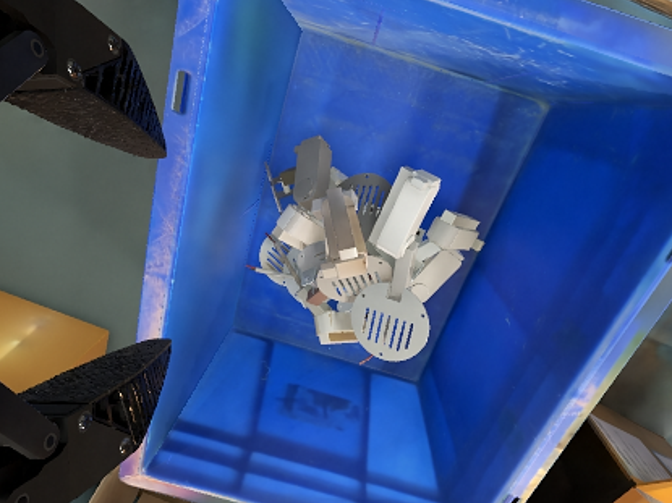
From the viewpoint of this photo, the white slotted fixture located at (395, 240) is thirty-four centimetres away.
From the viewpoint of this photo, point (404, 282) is thirty-seven centimetres away.
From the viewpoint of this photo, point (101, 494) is forty-two centimetres away.
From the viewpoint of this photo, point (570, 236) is thirty-two centimetres away.
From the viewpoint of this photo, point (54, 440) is ten centimetres away.
